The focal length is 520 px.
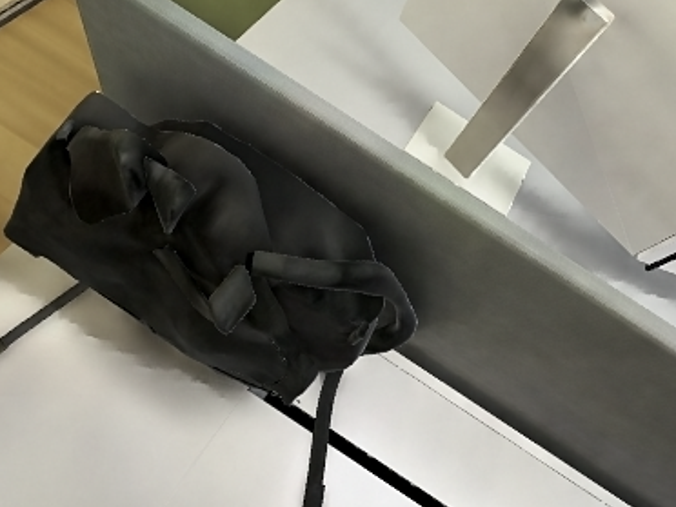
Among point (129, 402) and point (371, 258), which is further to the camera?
point (129, 402)

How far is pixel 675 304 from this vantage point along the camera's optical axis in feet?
3.288

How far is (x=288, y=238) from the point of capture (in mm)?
523

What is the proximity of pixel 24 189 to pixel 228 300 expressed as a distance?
0.850ft

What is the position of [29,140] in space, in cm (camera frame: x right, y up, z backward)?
(-93.2, 34.7, -159.1)

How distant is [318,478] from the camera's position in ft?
2.488

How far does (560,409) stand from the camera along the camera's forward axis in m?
0.733

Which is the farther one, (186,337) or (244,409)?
(244,409)

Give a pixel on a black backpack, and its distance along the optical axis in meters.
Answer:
(149,228), 0.513 meters

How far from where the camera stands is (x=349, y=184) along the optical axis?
1.830 ft

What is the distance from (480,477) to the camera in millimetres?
808

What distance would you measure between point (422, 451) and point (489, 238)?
1.417ft

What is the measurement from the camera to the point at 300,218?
1.771ft

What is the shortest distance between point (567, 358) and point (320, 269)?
33.0 cm

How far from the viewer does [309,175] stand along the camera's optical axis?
58.7cm

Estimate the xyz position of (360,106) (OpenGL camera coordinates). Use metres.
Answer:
(0.047, 0.297, -1.010)

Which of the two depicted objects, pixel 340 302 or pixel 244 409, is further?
pixel 244 409

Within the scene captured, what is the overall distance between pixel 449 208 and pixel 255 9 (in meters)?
1.373
